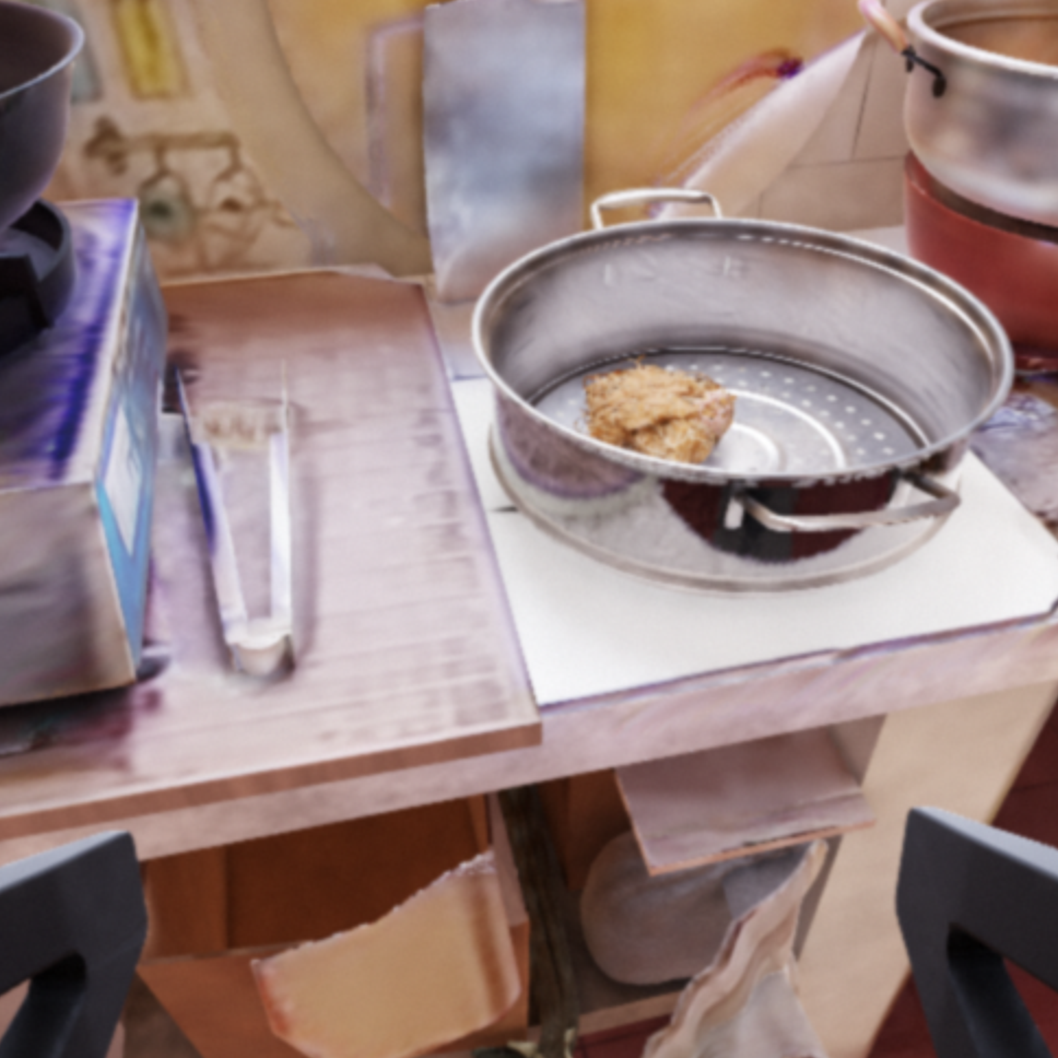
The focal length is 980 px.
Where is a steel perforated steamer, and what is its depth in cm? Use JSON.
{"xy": [753, 307], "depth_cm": 69.5}
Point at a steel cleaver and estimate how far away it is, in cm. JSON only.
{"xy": [506, 136], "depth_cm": 70.2}
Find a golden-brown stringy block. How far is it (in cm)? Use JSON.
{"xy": [615, 414], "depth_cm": 60.0}
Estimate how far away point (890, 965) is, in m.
0.804
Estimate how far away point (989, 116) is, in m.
0.609
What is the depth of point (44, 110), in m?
0.434
